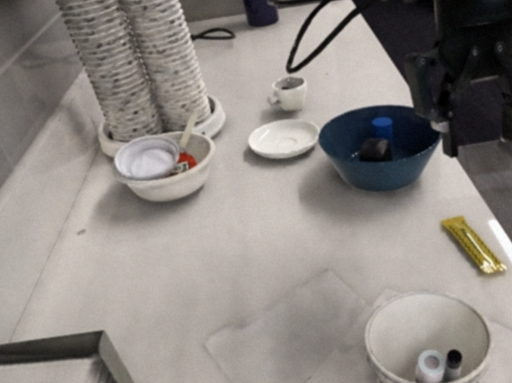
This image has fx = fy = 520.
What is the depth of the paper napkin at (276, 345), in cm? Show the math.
Actual size ≈ 16.3 cm
Endpoints: (229, 377), (355, 293)
Size in the image = sqrt((355 - 229)^2 + (377 - 293)^2) = 151 px
Depth = focal length * actual size / size in the image = 520 * 16.3 / 151 = 56.1 cm
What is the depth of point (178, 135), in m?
0.836
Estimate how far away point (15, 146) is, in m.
0.701
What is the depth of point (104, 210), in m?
0.779
